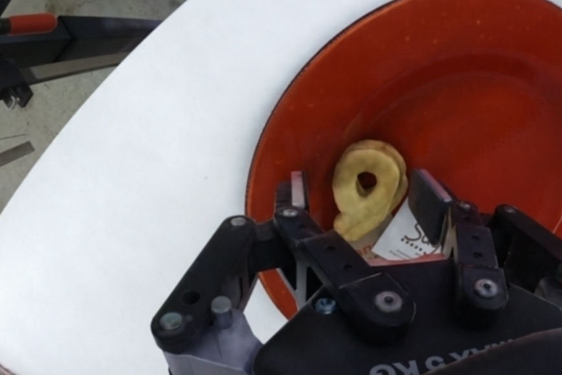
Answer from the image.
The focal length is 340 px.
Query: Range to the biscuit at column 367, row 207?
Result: Depth: 171 mm.
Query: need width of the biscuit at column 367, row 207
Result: Around 43 mm, I'd say.
